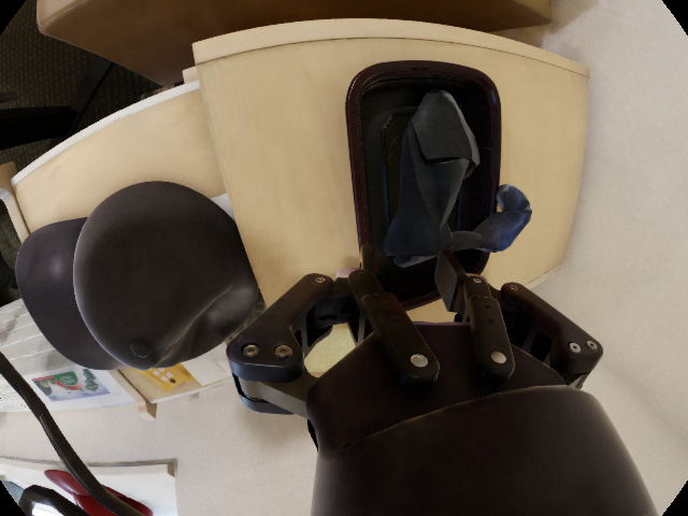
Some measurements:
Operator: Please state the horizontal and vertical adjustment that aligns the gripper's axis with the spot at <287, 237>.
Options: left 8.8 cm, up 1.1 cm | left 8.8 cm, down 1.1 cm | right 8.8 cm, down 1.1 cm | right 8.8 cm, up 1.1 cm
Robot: left 8.8 cm, down 1.1 cm
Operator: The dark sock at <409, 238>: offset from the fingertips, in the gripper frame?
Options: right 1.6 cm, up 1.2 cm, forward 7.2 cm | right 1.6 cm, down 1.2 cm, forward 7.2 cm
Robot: right 1.6 cm, down 1.2 cm, forward 7.2 cm
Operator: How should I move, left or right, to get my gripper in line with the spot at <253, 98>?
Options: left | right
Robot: left
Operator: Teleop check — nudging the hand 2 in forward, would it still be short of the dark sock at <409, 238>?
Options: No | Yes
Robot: Yes
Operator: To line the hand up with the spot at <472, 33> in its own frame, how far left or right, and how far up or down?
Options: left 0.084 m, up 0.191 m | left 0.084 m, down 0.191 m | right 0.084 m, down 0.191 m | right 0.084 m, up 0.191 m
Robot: right 0.084 m, up 0.191 m
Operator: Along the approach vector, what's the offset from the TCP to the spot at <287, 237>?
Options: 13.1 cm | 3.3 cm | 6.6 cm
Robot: 6.6 cm
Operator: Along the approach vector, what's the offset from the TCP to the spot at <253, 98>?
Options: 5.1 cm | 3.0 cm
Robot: 5.1 cm
